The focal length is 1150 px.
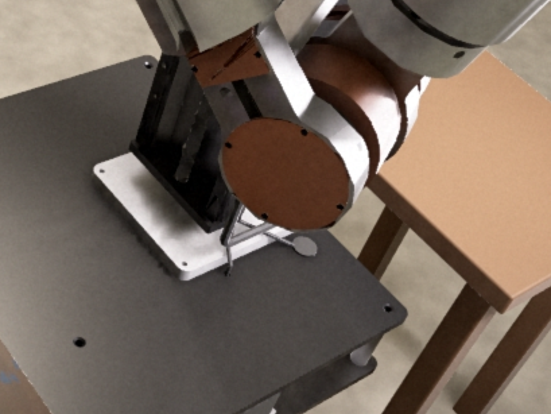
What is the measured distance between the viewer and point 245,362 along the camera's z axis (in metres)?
1.140

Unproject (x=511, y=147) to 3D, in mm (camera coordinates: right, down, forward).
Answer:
(274, -70, 1395)

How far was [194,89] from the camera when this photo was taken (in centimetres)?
119.0

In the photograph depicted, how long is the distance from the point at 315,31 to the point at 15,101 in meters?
0.821

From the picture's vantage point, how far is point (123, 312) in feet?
3.721

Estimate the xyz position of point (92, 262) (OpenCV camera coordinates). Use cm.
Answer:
(-18.7, 5.7, 116.7)

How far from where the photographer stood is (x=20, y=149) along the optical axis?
1.249 meters

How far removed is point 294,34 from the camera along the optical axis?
51.8 centimetres

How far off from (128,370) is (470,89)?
60.7 centimetres

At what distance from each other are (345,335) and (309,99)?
725 millimetres

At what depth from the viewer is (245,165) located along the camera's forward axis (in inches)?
20.71

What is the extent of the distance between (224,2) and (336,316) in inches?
31.09

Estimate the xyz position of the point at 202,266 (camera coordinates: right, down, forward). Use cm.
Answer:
(-7.5, 6.1, 119.2)

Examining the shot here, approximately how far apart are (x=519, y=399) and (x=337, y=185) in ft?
4.345

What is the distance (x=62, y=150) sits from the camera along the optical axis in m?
1.269

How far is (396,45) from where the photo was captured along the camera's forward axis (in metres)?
0.497

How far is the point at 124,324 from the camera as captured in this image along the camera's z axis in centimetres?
112.4
